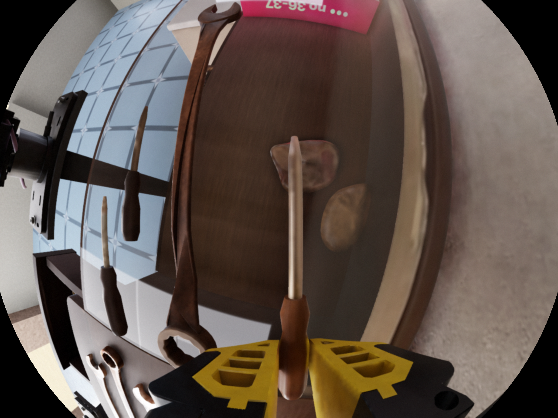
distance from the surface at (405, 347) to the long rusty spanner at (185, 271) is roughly 19 cm
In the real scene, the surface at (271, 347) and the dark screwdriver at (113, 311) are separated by 15 cm, point to point.
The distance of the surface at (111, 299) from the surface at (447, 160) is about 31 cm.
